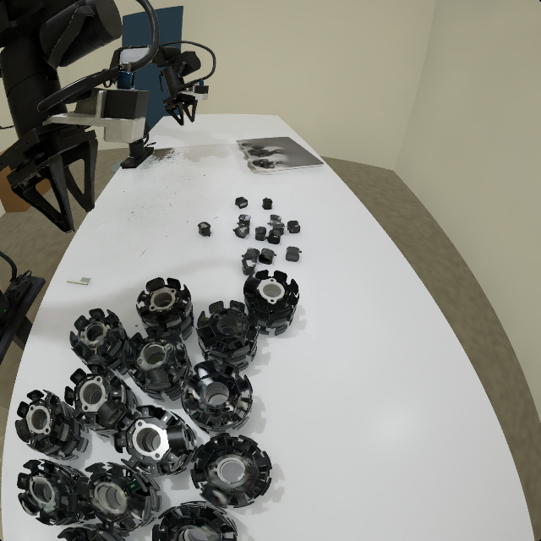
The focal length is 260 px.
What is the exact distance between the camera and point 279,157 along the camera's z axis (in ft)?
3.093

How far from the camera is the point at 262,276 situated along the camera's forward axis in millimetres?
419

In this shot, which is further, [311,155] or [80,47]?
[311,155]

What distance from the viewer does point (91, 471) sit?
7.21 inches

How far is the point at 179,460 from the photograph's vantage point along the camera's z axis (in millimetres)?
213

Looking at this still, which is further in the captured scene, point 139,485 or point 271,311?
point 271,311

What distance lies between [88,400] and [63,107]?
0.331 meters

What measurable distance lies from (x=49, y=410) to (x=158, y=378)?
0.161 meters

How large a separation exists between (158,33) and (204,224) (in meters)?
0.435

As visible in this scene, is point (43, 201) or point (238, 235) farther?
point (238, 235)

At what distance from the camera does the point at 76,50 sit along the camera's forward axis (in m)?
0.119

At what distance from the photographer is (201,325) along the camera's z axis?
1.176ft

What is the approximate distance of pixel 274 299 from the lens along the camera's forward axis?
38.5 cm

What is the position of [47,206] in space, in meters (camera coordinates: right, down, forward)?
(-0.213, -0.061, 0.183)

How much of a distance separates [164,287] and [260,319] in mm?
155

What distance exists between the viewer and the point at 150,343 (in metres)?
0.308

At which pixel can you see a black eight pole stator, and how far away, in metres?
(107, 407), 0.232 metres

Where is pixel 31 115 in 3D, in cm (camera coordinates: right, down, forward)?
(-20.6, -13.4, 13.0)
